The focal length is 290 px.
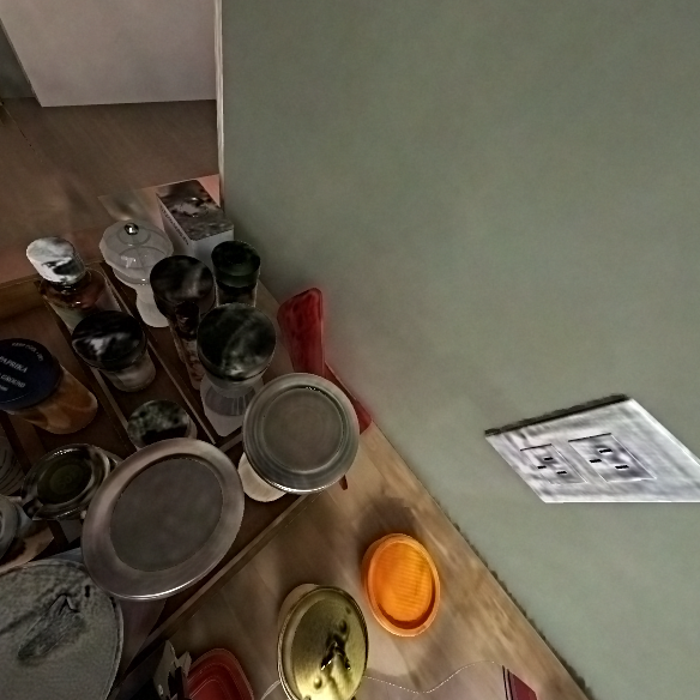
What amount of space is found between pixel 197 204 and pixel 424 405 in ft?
1.120

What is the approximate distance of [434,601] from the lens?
295 mm

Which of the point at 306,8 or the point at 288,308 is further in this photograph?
the point at 288,308

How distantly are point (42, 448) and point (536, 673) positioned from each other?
55.6 centimetres

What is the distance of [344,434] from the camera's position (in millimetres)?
160

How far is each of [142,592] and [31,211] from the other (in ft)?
6.483

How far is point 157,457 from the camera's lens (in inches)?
5.04

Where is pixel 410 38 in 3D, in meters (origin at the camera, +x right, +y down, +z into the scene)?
(0.031, -0.176, 0.165)

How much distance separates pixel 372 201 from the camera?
233 mm

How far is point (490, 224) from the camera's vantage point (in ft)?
0.610

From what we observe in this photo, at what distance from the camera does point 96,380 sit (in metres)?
0.253

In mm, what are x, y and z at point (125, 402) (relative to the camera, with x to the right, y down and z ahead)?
(-247, 55, 287)

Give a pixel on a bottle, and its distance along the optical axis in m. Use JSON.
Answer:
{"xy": [86, 299], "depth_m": 0.219}

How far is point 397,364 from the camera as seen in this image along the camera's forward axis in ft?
1.018

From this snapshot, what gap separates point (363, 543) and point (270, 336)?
10.63 inches

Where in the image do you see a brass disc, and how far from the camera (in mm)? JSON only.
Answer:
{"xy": [324, 659], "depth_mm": 210}

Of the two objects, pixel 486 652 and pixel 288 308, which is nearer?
pixel 288 308

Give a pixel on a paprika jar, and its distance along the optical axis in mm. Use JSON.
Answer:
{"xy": [6, 367], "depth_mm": 181}

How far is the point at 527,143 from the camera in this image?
6.15 inches

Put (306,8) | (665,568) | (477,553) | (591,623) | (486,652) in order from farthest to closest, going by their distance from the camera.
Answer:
(477,553) > (486,652) > (591,623) > (665,568) > (306,8)
